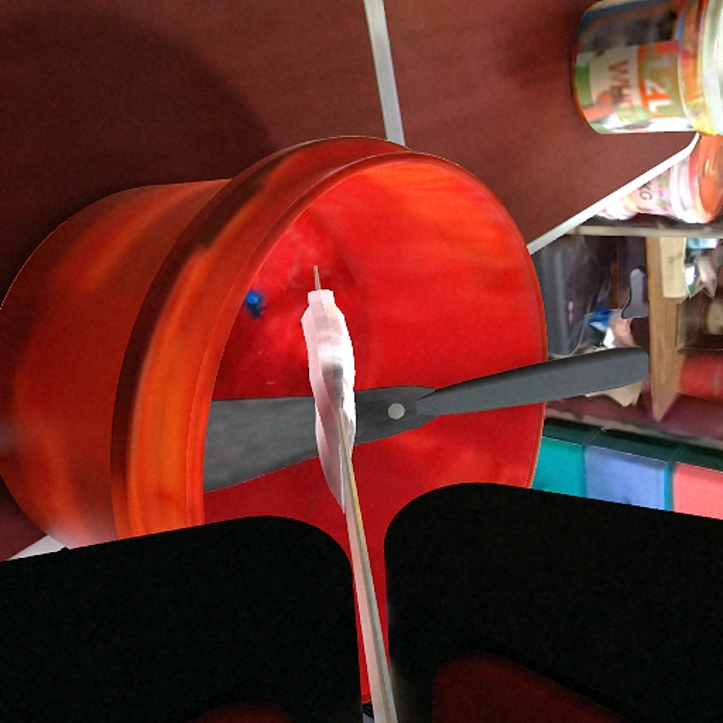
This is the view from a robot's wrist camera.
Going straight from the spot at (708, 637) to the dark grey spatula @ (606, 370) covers 12.6 in.
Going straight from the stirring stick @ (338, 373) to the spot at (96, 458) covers 4.9 in.
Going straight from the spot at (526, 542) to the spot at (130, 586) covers 1.9 in.
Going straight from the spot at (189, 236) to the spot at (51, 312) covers 3.8 in.
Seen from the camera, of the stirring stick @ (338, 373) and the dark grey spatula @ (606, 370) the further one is the dark grey spatula.
